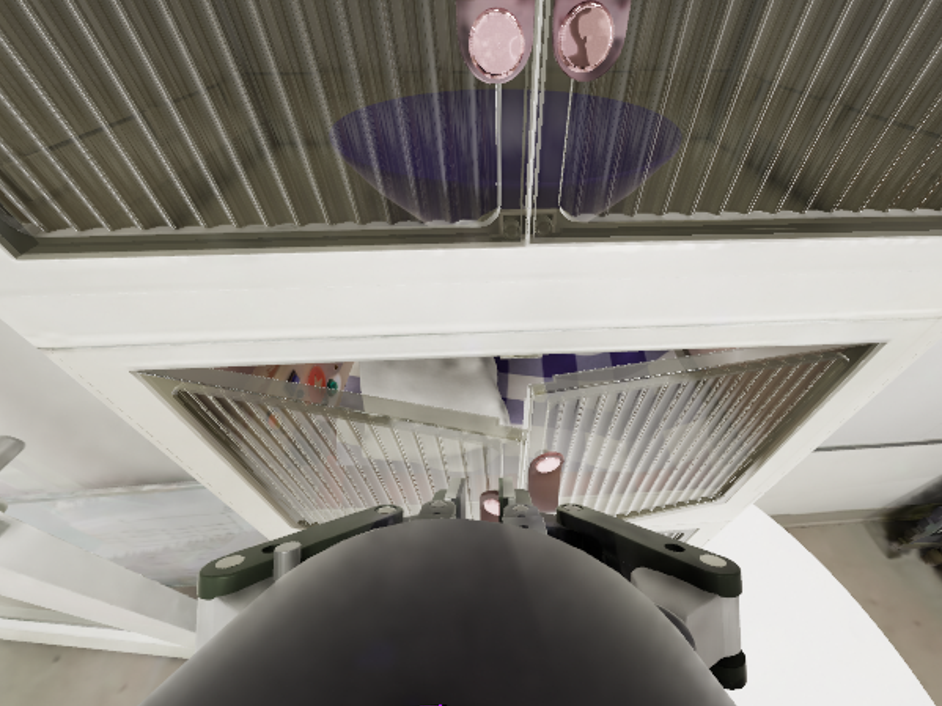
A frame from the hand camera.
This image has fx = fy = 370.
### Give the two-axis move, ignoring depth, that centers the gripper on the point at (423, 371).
8 centimeters left, 7 centimeters up.

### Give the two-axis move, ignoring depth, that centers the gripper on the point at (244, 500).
19 centimeters left, 4 centimeters down.

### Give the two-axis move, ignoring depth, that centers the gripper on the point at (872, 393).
24 centimeters right, 5 centimeters up.

